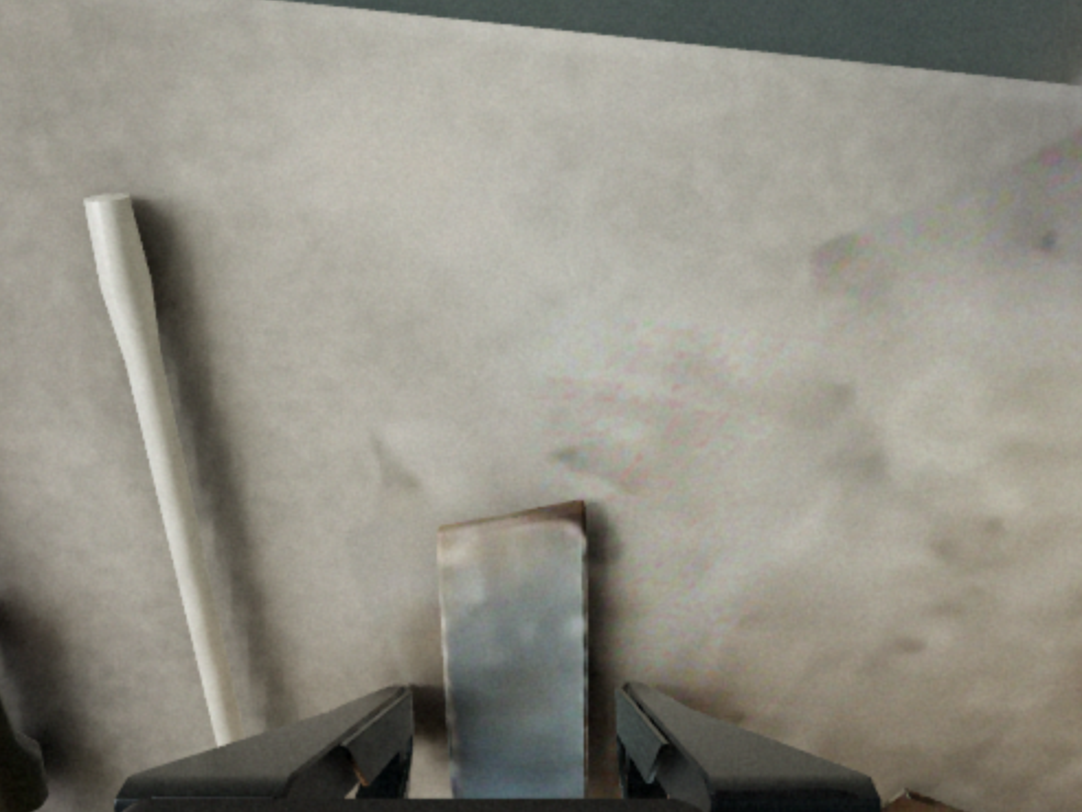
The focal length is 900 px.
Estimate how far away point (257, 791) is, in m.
0.107
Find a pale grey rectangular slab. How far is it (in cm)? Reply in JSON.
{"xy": [519, 727], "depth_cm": 18.3}
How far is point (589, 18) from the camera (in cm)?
13.3
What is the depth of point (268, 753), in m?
0.121
